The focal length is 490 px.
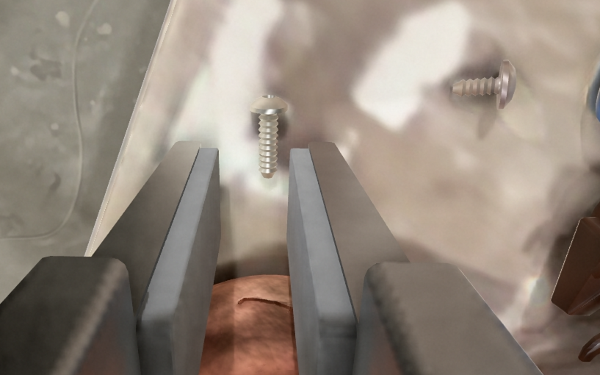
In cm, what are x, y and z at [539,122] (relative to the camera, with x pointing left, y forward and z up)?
(-4.7, 10.7, 1.3)

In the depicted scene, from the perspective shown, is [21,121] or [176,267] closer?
[176,267]

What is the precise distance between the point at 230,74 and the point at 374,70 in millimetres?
27

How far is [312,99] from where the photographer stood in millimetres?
94

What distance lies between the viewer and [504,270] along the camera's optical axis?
120 mm

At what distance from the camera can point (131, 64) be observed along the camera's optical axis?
2.792 feet

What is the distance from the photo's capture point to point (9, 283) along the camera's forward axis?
94.0 cm

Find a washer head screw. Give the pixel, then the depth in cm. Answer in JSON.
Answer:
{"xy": [507, 82], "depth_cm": 9.2}

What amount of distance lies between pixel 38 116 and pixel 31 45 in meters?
0.121

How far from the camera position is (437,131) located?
102mm

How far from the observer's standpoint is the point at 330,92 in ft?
0.308

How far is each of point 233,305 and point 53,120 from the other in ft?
2.897

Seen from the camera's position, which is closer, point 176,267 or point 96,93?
point 176,267

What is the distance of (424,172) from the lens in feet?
0.344

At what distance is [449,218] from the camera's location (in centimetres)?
11.1

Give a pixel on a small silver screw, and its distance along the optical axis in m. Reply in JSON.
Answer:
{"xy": [270, 106], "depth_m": 0.086}

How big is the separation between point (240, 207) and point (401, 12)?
0.046 meters

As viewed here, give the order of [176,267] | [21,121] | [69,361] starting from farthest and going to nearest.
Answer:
[21,121] → [176,267] → [69,361]

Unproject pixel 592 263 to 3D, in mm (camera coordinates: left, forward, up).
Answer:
(-57, 104, -15)
